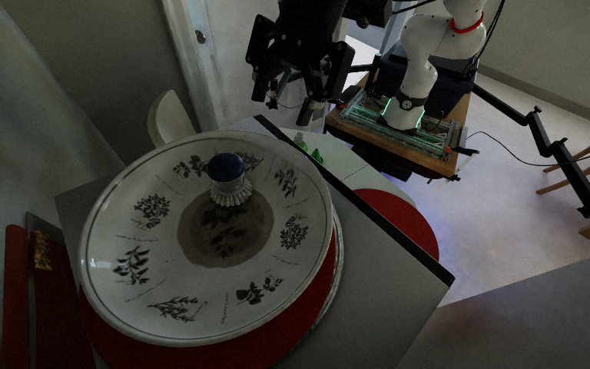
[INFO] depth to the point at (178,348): 27 centimeters
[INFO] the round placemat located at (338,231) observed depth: 38 centimeters
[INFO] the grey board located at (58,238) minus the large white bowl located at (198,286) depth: 11 centimeters
